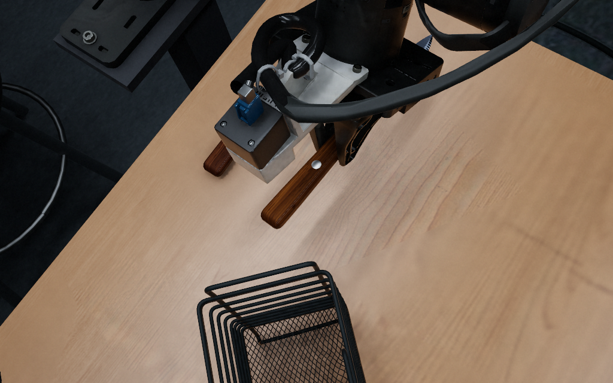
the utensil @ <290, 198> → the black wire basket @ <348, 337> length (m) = 0.121
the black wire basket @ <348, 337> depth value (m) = 0.397
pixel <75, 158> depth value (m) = 1.151
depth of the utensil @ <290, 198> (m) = 0.479
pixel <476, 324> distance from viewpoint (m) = 0.497
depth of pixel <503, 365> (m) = 0.485
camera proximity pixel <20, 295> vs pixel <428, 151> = pixel <428, 151>
